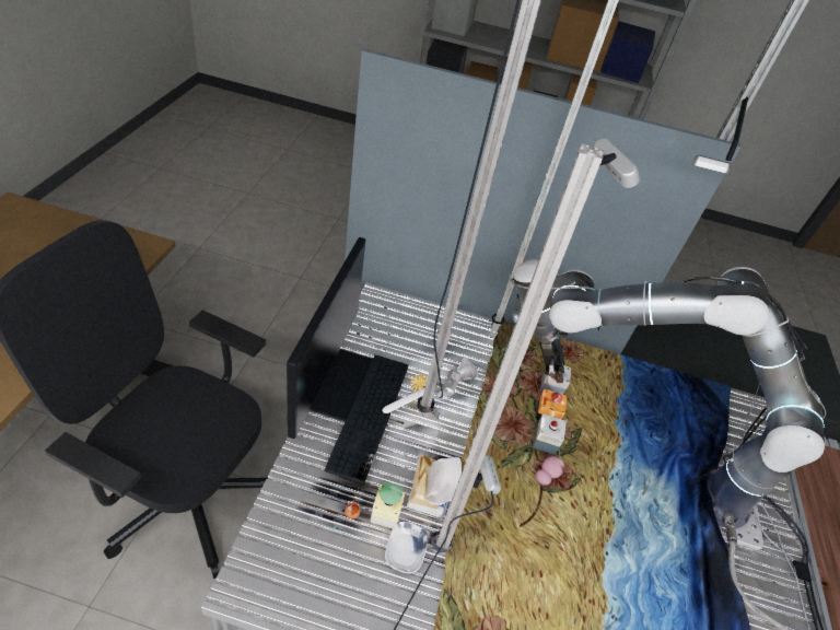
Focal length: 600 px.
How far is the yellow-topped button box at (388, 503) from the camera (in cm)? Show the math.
Actual size ~ 11.9 cm
Edge pixels: (382, 525), (394, 483)
Size in the image = sqrt((394 - 382)**2 + (525 - 483)**2) = 44 px
Depth = focal length * actual size / size in the image = 600 * 11.9 / 44 = 162.3 cm
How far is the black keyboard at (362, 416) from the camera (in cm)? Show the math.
Actual size ~ 11.5 cm
Edge pixels: (350, 411), (385, 425)
Size in the image = sqrt((385 - 350)**2 + (425 - 411)**2) = 38 px
Depth = focal length * actual size / size in the image = 600 * 11.5 / 38 = 181.6 cm
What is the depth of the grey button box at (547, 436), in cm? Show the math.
Actual size ~ 10.8 cm
Edge pixels: (543, 451), (555, 417)
Size in the image = sqrt((555 - 543)**2 + (451 - 417)**2) = 36 px
Depth = focal length * actual size / size in the image = 600 * 10.8 / 36 = 180.0 cm
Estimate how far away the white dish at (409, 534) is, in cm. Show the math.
Actual size ~ 12.3 cm
Edge pixels: (399, 570), (414, 523)
Size in the image = sqrt((414 - 399)**2 + (570 - 523)**2) = 49 px
Depth = focal length * actual size / size in the image = 600 * 12.3 / 49 = 150.6 cm
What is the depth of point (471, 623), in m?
1.42
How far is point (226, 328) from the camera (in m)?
2.03
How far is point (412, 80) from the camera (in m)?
1.69
